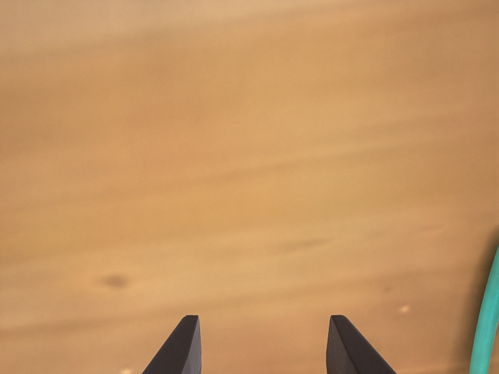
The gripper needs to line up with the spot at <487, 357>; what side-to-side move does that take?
right: 8 cm
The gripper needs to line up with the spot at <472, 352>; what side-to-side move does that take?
right: 8 cm
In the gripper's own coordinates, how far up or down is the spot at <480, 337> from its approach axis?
down: 5 cm
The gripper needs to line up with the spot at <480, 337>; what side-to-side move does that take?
right: 8 cm
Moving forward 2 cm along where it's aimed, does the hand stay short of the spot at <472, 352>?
yes
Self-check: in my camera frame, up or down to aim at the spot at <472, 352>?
down
